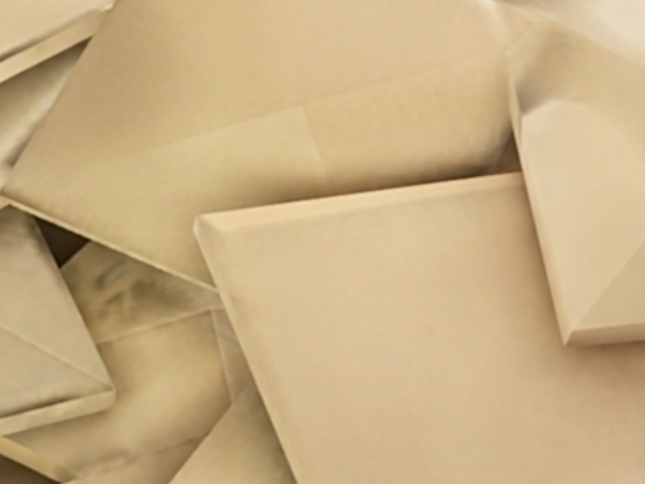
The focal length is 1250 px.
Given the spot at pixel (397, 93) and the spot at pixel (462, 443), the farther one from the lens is the spot at pixel (397, 93).
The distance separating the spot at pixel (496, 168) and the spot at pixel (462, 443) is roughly 9 centimeters.
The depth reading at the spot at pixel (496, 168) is 25 centimeters.
